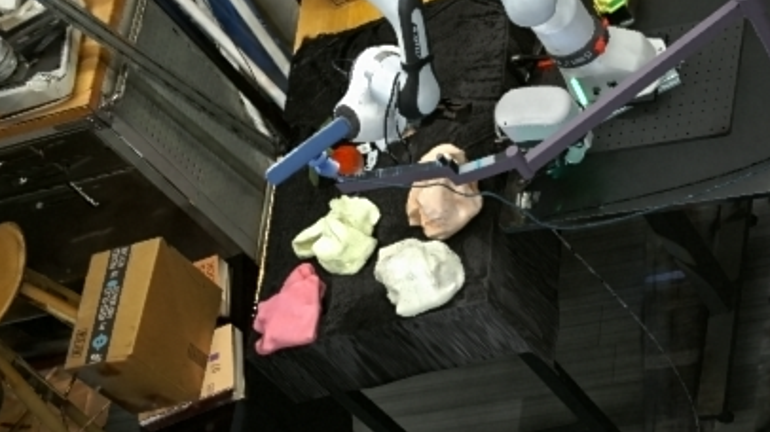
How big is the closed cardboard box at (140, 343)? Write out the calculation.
True size ≈ 43.9 cm
Edge pixels: (126, 410), (164, 238)
Apparent size = √((164 - 126)² + (410 - 238)²) = 176 px
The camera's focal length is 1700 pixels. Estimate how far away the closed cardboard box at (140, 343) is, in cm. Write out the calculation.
Depth = focal length × true size / apparent size = 1700 × 43.9 / 176 = 424.0 cm
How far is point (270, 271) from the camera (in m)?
3.799
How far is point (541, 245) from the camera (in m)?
3.773
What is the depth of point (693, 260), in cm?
400.6
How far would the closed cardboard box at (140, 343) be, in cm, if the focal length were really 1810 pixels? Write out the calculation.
Depth = focal length × true size / apparent size = 1810 × 43.9 / 176 = 451.5 cm
